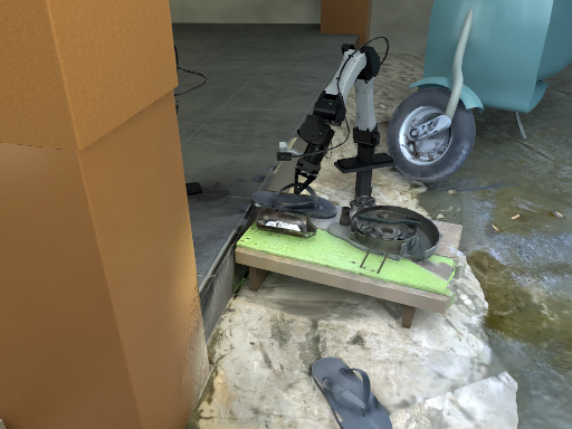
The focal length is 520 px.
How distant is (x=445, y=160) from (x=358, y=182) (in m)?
0.328

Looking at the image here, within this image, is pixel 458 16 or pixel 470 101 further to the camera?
pixel 458 16

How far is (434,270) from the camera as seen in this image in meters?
1.332

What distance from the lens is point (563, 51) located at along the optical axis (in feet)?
7.928

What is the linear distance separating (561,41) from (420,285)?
5.717ft

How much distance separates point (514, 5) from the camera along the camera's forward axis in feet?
6.231

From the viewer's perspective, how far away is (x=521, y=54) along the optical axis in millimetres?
1957

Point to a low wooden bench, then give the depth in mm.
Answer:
(266,247), 1403 mm

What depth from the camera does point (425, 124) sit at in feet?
6.155

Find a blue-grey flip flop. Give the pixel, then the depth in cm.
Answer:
(340,396), 112.6 cm

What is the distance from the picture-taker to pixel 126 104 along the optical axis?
711mm

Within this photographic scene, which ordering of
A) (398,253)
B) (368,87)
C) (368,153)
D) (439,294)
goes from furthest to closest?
(368,153) > (368,87) > (398,253) > (439,294)

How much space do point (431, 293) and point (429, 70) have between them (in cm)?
129.3

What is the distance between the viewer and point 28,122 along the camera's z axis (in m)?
0.620

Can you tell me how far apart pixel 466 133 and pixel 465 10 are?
0.530m

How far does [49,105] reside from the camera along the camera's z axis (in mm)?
600

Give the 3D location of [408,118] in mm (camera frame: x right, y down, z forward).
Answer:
(479, -374, 2018)

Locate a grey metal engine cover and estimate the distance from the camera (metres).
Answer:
(380, 239), 1.357 metres

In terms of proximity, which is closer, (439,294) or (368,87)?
(439,294)

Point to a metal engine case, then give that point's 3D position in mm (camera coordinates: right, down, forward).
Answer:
(264, 215), at (-64, 2, 1518)

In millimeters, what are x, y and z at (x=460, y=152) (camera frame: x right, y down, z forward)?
(628, -223, 1851)
